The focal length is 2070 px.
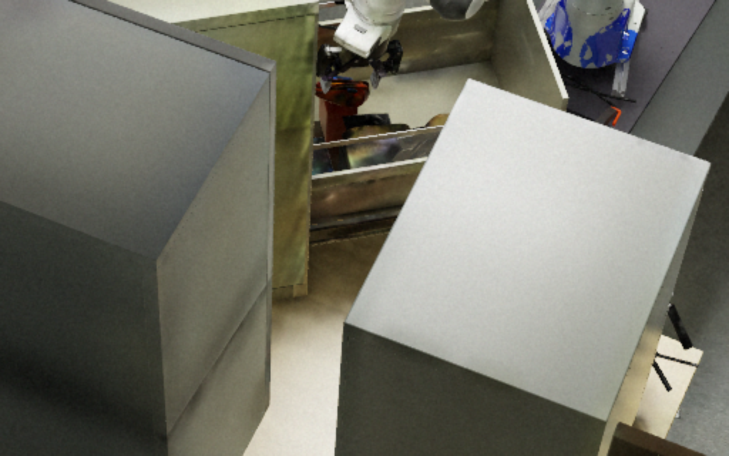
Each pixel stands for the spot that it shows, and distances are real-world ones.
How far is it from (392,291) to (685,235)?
466 millimetres

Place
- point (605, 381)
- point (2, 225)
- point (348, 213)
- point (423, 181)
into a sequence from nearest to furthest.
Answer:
point (2, 225), point (605, 381), point (423, 181), point (348, 213)

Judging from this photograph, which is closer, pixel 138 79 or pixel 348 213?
pixel 138 79

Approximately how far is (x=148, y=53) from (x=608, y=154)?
871mm

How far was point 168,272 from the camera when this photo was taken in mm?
2254

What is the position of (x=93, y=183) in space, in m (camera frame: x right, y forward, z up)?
(-0.295, 2.250, 0.049)

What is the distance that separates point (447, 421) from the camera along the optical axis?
288.5 cm

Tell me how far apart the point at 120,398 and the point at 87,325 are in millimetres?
140

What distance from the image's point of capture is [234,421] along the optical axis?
9.183 ft

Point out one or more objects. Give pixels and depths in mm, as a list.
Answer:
- black tripod [685, 338]: 3396 mm

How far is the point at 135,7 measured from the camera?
9.807 ft

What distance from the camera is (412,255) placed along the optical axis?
9.409 feet

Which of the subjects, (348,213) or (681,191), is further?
(348,213)

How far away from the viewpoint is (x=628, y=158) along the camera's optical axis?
9.790ft

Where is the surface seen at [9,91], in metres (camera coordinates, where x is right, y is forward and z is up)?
(-0.398, 2.320, 0.152)

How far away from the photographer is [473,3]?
131.33 inches

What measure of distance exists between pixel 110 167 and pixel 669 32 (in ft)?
7.230

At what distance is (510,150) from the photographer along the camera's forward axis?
117.46 inches
